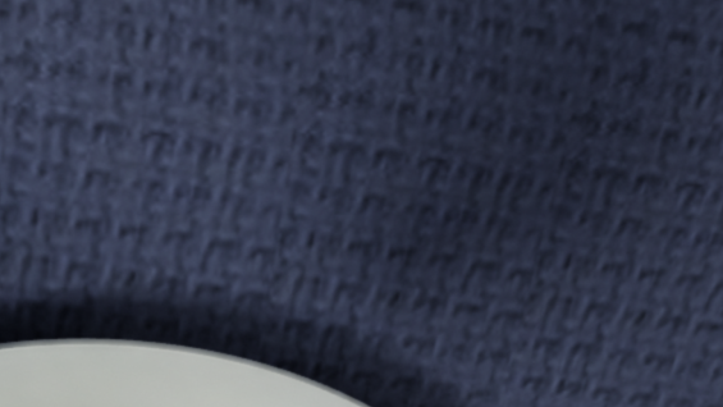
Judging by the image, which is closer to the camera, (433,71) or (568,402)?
(433,71)

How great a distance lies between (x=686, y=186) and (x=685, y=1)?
42 millimetres

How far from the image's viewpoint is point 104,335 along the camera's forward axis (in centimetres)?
27.1

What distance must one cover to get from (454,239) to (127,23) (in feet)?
0.28

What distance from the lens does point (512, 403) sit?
29.6cm

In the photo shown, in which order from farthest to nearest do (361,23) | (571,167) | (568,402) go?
1. (568,402)
2. (571,167)
3. (361,23)

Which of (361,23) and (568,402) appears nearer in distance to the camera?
(361,23)

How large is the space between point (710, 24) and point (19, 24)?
0.469ft

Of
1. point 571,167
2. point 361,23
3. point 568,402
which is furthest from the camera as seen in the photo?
point 568,402

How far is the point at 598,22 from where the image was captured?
261mm

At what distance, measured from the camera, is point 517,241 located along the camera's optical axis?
0.912 ft

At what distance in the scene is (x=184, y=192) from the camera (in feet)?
0.85

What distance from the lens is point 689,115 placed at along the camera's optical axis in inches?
10.73

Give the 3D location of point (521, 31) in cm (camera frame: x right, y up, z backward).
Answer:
(3.3, 3.6, -25.9)

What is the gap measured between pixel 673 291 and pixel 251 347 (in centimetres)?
10.0

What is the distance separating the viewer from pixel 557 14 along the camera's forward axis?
258mm

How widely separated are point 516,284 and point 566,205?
22 mm

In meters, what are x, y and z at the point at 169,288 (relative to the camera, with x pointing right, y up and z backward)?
(-0.042, -0.019, -0.269)

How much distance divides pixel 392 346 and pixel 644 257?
61 mm

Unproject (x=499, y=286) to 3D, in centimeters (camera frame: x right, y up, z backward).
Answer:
(3.2, -1.9, -28.2)

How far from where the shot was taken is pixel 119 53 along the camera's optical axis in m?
0.25

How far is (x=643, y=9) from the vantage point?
0.857ft

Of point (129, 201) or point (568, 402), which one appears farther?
point (568, 402)
